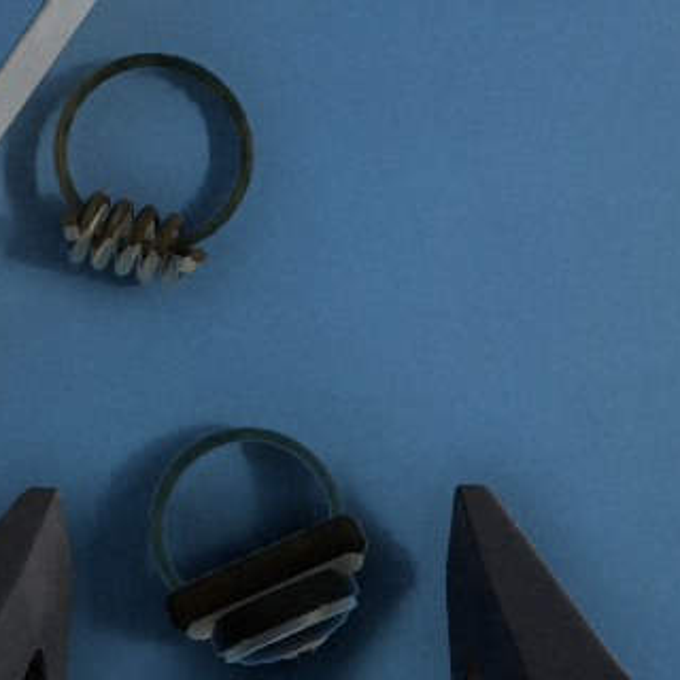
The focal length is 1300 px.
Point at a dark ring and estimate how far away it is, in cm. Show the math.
Pixel: (281, 610)
Opposite edges: (228, 429), (288, 658)
Size in pixels = √((288 - 228)² + (658 - 429)²) = 237 px
True size ≈ 2.3 cm
Depth = focal length · true size / size in pixels = 1300 · 2.3 / 237 = 12.6 cm
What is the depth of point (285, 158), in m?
0.13
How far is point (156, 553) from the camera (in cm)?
12.8
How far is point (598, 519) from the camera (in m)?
0.14
